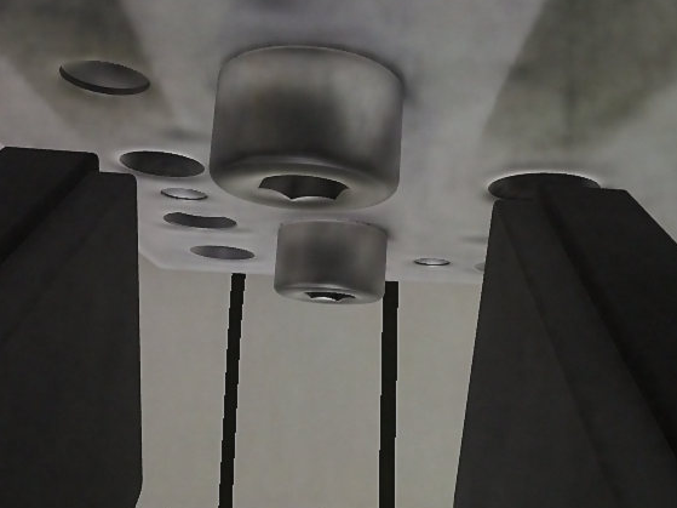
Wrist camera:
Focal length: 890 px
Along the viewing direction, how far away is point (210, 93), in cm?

It's about 6.8 centimetres away.

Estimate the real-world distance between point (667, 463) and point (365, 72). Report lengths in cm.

Somewhere around 3.4 centimetres.

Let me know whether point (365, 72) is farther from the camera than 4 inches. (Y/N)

N

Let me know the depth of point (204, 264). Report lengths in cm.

The camera is 13.6 centimetres from point (204, 264).

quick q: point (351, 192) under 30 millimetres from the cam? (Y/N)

N

